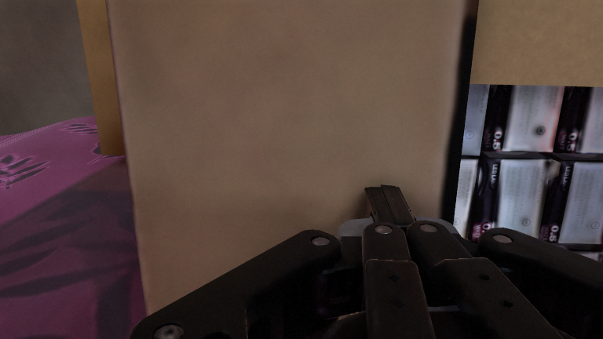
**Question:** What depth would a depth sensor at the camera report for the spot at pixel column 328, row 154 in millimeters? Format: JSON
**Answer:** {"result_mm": 162}

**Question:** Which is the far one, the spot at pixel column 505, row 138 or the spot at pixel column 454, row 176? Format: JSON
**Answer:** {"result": "spot at pixel column 505, row 138"}

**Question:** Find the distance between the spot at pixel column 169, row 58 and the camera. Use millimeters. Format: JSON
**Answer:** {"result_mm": 158}

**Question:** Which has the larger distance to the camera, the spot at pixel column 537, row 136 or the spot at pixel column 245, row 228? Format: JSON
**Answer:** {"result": "spot at pixel column 537, row 136"}

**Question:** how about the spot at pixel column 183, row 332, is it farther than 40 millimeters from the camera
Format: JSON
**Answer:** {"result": true}

